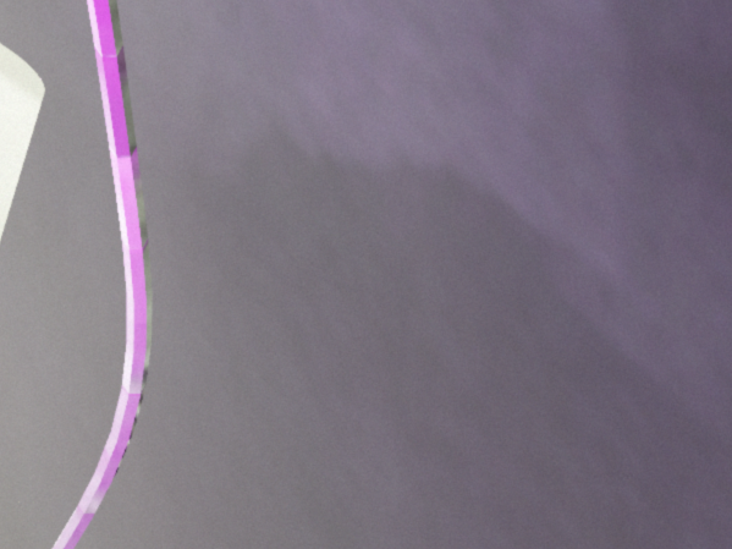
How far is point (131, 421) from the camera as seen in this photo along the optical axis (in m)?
0.79

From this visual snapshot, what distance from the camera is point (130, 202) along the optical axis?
2.270 ft

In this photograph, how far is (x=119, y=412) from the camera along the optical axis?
2.596 feet

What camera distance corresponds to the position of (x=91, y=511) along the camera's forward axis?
0.85m
